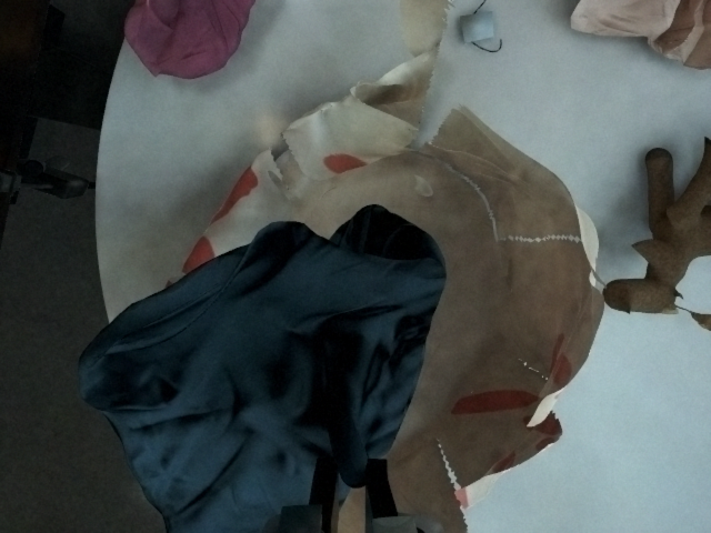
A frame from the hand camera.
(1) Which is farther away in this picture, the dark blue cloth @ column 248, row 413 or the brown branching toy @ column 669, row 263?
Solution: The brown branching toy
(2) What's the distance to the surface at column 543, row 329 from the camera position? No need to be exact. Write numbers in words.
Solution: Forty-seven centimetres
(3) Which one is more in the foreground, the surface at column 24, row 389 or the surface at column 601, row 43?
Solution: The surface at column 601, row 43
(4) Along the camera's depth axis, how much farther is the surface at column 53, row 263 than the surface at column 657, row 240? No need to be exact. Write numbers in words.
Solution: Seventy-eight centimetres
